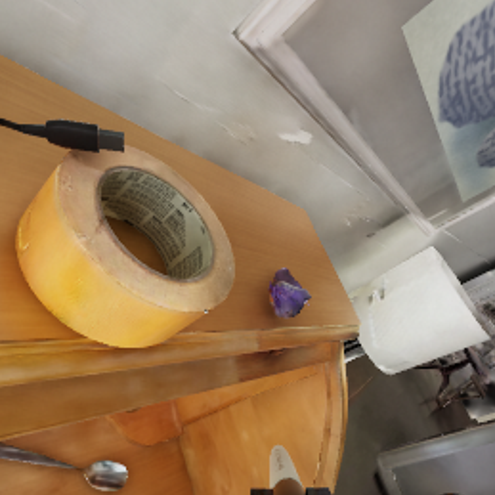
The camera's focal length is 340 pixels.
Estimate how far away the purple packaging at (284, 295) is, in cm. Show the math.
True span ≈ 3.7 cm
Edge pixels: (273, 283), (299, 312)
Span in pixels = √((299 − 273)² + (312 − 283)²) = 39 px
Depth = focal length × true span ÷ span in pixels = 340 × 3.7 ÷ 39 = 32.3 cm
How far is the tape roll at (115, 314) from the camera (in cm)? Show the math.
True span ≈ 9.9 cm
Edge pixels: (50, 177), (193, 321)
Span in pixels = √((193 − 50)² + (321 − 177)²) = 203 px
Depth = focal length × true span ÷ span in pixels = 340 × 9.9 ÷ 203 = 16.6 cm
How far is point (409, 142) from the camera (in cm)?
56.3
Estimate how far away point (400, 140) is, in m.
0.549
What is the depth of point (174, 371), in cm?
27.4
